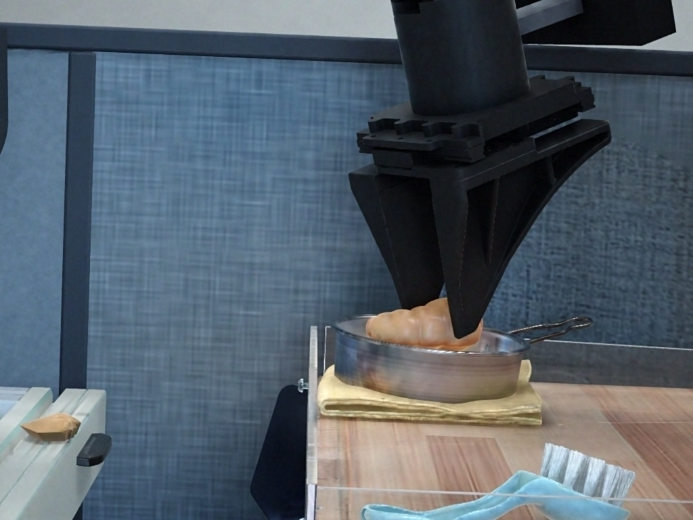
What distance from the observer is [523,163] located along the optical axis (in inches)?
32.99

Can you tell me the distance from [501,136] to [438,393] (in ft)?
0.406

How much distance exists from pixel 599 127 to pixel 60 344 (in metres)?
0.324

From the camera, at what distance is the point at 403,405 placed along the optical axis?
0.841 meters

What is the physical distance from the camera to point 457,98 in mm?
841

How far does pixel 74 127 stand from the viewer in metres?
0.987

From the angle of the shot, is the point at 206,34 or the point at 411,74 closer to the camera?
the point at 411,74

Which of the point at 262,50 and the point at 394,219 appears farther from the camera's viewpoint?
the point at 262,50

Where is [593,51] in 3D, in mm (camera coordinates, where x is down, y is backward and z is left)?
(-112, -984, -133)

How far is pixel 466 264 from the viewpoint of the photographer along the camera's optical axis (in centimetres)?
84.9

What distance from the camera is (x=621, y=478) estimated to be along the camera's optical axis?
629mm

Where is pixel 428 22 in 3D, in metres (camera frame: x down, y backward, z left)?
(-0.108, -0.833, -0.037)

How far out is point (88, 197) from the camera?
0.990m

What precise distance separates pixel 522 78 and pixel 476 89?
27mm

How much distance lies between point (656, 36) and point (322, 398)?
23.7cm

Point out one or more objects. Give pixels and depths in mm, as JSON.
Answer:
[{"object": "silver metal pan", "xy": [496, 361], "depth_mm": 853}, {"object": "yellow cloth", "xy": [370, 400], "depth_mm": 839}]

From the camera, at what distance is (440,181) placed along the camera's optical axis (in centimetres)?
82.5
